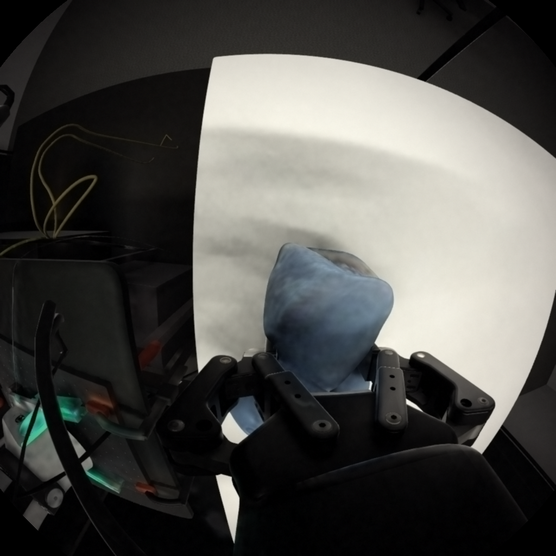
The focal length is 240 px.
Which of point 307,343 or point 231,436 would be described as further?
point 231,436

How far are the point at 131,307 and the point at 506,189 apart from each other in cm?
105.8

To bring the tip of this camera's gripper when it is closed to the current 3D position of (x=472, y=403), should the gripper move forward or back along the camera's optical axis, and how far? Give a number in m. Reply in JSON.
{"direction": "back", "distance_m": 0.101}

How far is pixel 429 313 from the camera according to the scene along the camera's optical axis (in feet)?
0.749

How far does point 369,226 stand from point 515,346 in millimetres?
344

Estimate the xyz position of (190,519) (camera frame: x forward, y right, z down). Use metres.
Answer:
(0.606, -0.378, 1.042)

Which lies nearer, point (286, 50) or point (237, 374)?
point (237, 374)

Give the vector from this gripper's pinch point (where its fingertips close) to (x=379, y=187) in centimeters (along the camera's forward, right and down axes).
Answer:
(3.4, 6.9, -12.9)

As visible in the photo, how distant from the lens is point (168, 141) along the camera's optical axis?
1.061 meters

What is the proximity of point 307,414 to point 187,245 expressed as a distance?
1231mm

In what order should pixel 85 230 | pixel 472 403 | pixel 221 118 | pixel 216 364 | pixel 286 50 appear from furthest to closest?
pixel 85 230 > pixel 286 50 > pixel 221 118 > pixel 216 364 > pixel 472 403

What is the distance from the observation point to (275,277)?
0.435ft

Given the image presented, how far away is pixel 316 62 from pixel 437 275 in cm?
25.9

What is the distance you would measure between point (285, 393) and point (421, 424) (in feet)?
0.178

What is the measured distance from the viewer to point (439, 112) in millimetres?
180

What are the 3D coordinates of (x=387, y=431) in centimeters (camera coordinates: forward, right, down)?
(6.2, 3.6, 5.0)

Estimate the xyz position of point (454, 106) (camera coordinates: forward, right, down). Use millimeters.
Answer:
(176, 208, -202)

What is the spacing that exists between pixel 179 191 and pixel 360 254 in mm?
1165

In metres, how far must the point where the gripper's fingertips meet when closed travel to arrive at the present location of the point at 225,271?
0.104

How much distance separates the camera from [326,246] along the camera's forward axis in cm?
21.4

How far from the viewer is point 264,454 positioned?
6.0cm

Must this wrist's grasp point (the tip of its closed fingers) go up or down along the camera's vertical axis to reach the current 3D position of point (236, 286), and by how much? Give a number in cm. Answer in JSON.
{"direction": "up", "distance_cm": 3.5}

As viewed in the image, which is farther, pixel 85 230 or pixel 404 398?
pixel 85 230

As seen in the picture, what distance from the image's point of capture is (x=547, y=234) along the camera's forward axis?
0.205 metres

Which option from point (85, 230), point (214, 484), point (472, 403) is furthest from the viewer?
point (85, 230)

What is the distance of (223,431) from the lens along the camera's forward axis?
0.864 feet

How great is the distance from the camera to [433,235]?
0.690 ft
